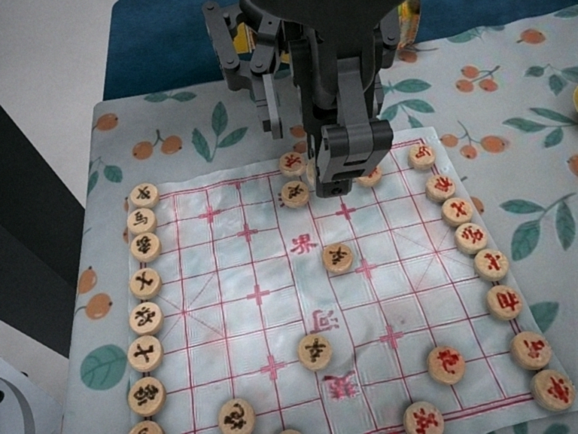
I'm checking: the wooden xiangqi disc at 530,350 further than 69 cm from the camera? Answer yes or no.

no

Report the point-to-point distance between the wooden xiangqi disc at 530,350 and the spot at pixel 445,394. Answer in cm.

6.6 cm

What's the depth of the spot at pixel 312,334 in this frame, in cm?

31.9 cm

How far off is the spot at pixel 409,29 from whoever took this picture, in cm?

47.7 cm

